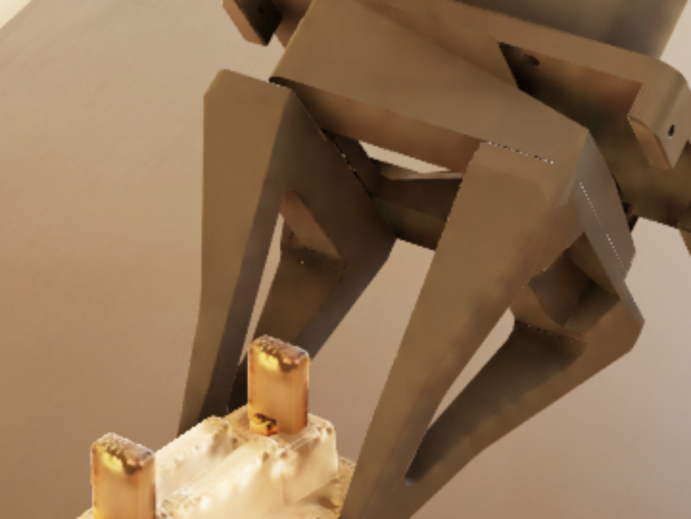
What depth does the camera see the point at column 22, row 444 at in cm?
84.1 centimetres.
Calculate the distance from the point at column 185, row 172 to the point at column 661, row 454. [cm]
24.3 centimetres.
How far away from the viewer does the point at column 185, row 172 sit in cm?
100.9 centimetres.
Is the point at column 561, row 204 at less than 71 centimetres from the camera? (Y/N)
Y.
Assess if the point at column 661, row 454 is at a larger distance from the camera than the point at column 498, row 104. (Y/N)
Y.
Tell me which of the point at column 285, row 68 and the point at column 668, row 518 is more distant from the lens.
The point at column 668, row 518.
The point at column 498, row 104 to the point at column 22, row 444, how far in cm?
35.3 centimetres.
